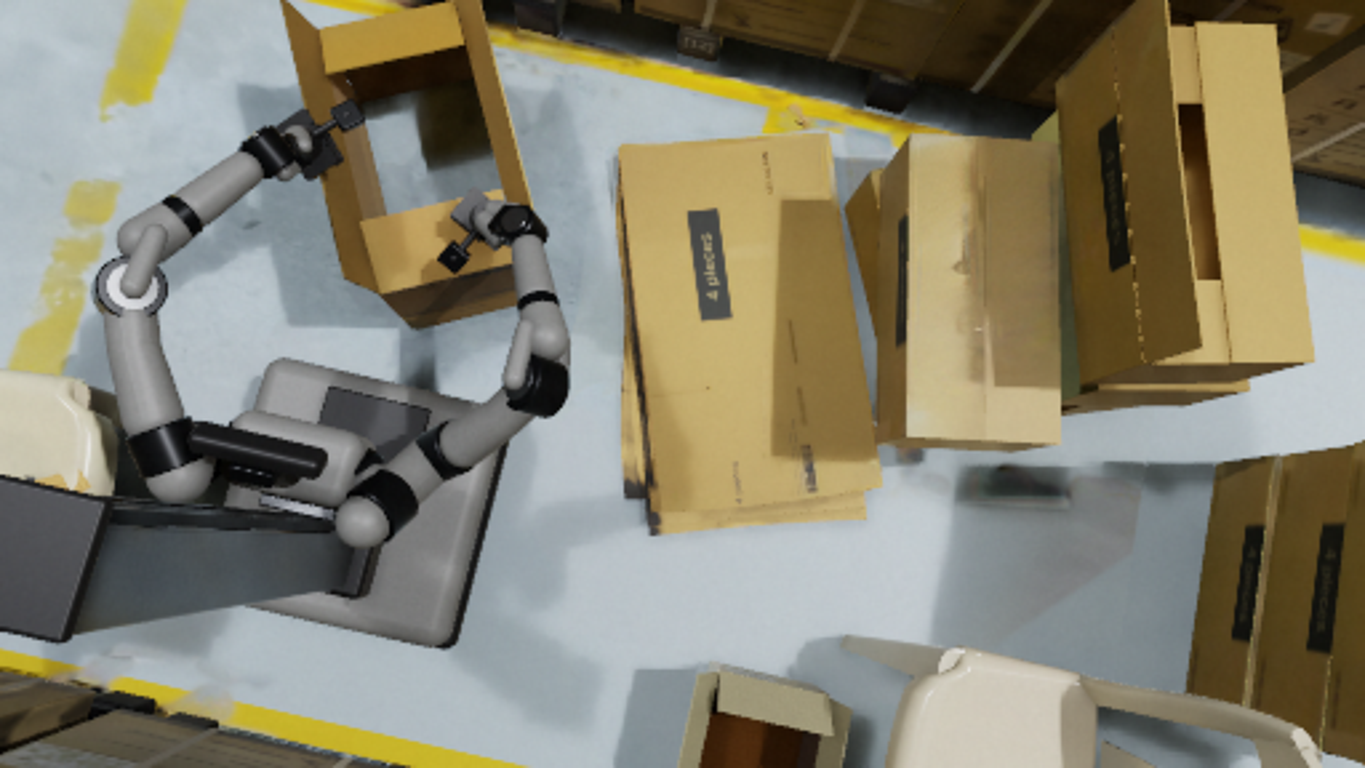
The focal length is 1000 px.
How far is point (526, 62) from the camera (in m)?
2.273
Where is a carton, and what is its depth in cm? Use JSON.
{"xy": [1195, 97], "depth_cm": 157.8}
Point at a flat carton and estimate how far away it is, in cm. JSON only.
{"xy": [859, 494], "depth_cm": 214.9}
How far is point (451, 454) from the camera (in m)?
1.553
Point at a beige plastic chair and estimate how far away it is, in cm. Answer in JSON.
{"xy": [987, 724], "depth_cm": 170.1}
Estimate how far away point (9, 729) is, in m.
1.607
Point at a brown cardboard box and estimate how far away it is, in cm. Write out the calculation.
Pixel: (993, 252)
Opposite edges: (967, 136), (967, 450)
Apparent size = 450 − 136 = 314 px
Physical size ≈ 56.3 cm
Distance = focal length × physical size / apparent size = 1000 × 56.3 / 314 = 179.3 cm
